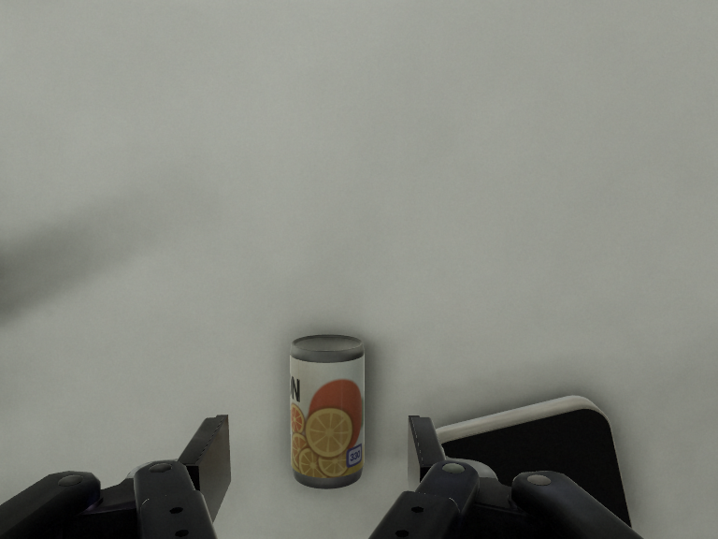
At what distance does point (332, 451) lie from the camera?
228 millimetres

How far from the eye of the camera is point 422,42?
23.7cm

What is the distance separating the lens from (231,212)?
0.805 ft

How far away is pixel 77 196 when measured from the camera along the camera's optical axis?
0.802ft

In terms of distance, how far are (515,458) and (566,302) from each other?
0.206 feet

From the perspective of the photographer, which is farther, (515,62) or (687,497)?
(687,497)

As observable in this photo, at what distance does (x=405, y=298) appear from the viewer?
24.9 cm

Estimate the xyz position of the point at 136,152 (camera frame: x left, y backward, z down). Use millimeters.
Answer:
(85, -242, -44)

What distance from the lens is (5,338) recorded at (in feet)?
0.82

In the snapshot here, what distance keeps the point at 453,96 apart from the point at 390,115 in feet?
0.08

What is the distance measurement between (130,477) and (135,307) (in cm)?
10.5

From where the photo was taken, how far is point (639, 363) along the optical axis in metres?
0.25

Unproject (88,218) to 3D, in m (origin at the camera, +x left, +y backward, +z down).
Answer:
(0.104, -0.246, -0.020)

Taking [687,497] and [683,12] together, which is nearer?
[683,12]

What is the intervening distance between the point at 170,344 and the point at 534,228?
14.9cm

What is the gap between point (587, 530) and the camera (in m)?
0.12
